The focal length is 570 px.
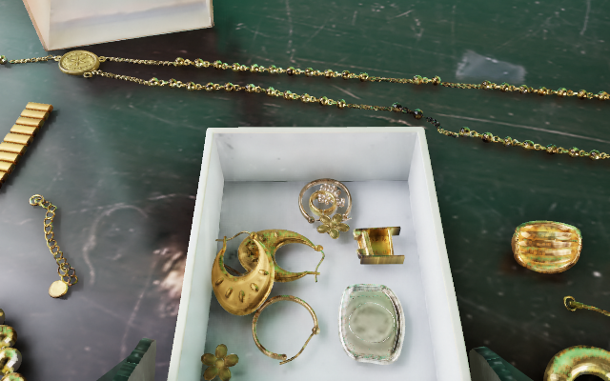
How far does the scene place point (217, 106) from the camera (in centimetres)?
20.9

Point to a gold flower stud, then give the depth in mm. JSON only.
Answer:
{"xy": [224, 363], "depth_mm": 143}

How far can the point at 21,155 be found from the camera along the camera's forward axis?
0.193m

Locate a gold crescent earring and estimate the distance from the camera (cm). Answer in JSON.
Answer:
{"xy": [260, 284], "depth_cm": 15.2}

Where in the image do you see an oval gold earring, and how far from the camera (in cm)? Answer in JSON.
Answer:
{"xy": [560, 250], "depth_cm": 16.7}

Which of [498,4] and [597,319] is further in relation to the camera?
[498,4]

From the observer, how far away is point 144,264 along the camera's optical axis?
167mm

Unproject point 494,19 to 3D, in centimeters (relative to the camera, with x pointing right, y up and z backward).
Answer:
(8.1, 7.3, -24.3)

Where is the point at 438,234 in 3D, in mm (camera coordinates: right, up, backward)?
(34, -11, -143)

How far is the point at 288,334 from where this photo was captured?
15.2 cm

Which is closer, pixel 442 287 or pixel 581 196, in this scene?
pixel 442 287

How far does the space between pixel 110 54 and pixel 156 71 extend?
2.3 cm

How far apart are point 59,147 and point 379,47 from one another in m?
0.128

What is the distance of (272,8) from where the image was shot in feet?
0.813

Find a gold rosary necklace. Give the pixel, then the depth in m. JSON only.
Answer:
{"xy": [66, 65], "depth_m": 0.221}

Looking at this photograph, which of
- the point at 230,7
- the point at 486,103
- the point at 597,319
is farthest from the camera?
the point at 230,7

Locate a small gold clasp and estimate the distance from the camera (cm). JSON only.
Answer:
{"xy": [381, 250], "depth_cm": 16.6}

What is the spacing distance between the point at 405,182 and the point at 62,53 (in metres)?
0.147

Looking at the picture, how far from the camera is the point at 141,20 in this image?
0.789 ft

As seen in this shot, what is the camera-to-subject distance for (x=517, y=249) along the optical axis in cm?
16.2

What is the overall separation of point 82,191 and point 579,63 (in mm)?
193

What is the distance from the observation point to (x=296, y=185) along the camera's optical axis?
184 millimetres
